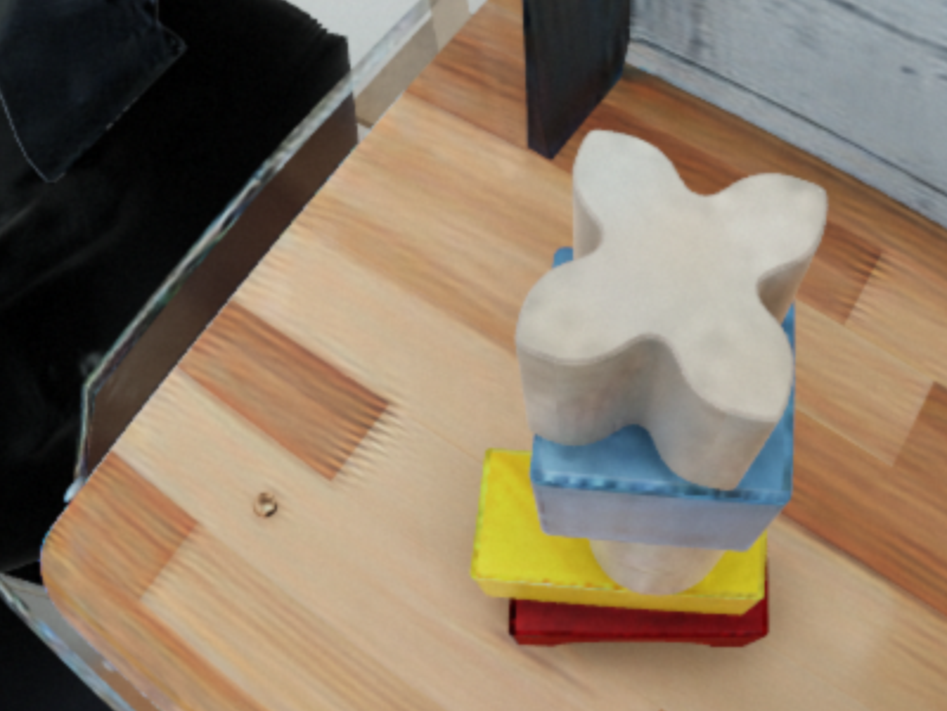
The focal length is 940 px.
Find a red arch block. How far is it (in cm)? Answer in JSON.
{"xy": [571, 624], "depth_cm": 20.7}
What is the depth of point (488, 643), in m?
0.237
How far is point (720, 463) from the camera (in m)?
0.089
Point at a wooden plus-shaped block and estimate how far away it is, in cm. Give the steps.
Pixel: (635, 340)
Edge pixels: (540, 278), (788, 341)
Apparent size = sqrt((788 - 540)^2 + (341 - 278)^2) = 256 px
Physical size: about 2.3 cm
Depth = focal length * physical size / apparent size = 940 * 2.3 / 256 = 8.4 cm
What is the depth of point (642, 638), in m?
0.205
